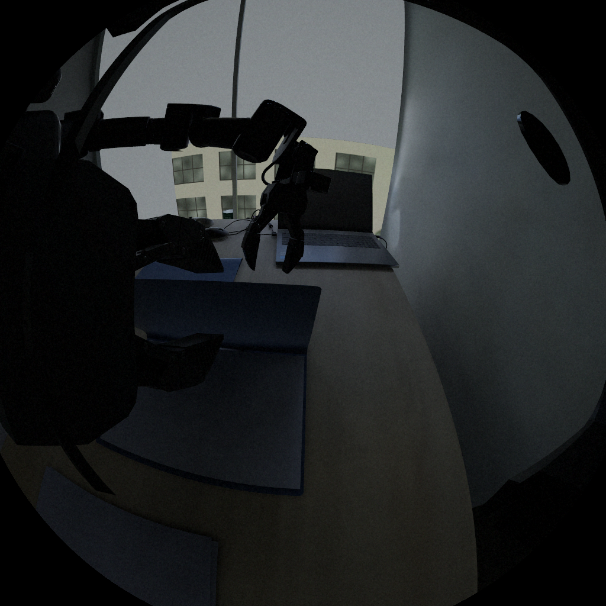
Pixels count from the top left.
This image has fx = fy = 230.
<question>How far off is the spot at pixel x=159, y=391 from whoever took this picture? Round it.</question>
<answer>That's 12 in.</answer>
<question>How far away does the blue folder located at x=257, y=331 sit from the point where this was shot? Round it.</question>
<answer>About 11 in from the camera.</answer>
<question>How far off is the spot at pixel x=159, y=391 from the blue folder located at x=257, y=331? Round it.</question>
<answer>About 8 in apart.</answer>
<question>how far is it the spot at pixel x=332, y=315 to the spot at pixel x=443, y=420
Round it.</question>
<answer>My estimate is 11 in.</answer>
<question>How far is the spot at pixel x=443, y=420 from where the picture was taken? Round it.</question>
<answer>Looks like 11 in.</answer>
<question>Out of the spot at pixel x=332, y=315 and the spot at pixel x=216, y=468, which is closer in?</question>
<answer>The nearer one is the spot at pixel x=216, y=468.</answer>
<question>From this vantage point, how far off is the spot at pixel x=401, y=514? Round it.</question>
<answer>It's 7 in away.</answer>
